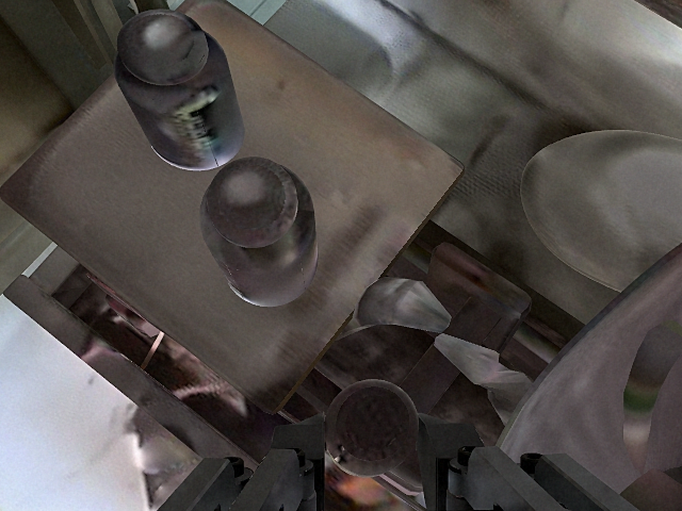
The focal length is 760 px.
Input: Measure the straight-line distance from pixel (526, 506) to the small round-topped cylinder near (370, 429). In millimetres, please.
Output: ~75 millimeters
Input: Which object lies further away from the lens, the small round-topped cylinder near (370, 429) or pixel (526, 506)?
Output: It's the small round-topped cylinder near (370, 429).
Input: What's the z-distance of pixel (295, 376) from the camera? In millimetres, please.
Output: Roughly 366 millimeters from the viewpoint.
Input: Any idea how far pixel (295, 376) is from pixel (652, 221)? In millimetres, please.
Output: Estimated: 244 millimeters.
